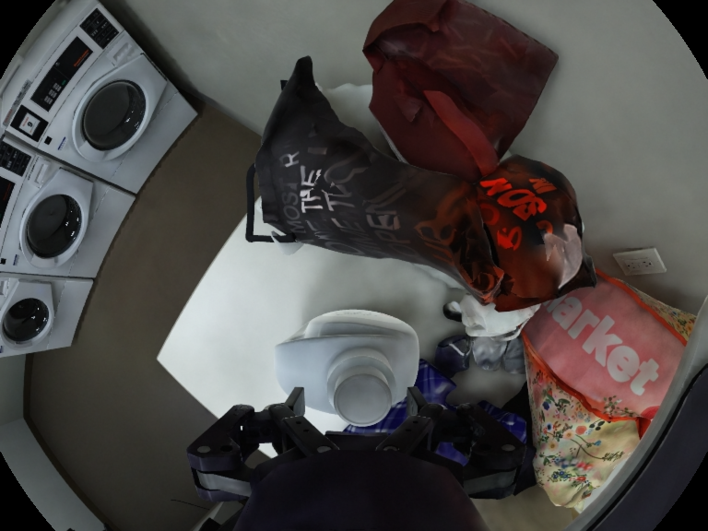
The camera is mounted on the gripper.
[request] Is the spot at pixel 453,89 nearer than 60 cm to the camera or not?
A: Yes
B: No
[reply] A: Yes
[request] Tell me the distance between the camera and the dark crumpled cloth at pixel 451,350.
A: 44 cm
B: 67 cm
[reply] A: 44 cm
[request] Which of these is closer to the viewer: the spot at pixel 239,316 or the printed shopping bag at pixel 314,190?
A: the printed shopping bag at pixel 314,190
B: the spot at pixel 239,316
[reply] A: the printed shopping bag at pixel 314,190
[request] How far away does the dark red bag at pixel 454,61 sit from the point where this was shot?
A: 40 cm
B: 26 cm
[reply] B: 26 cm
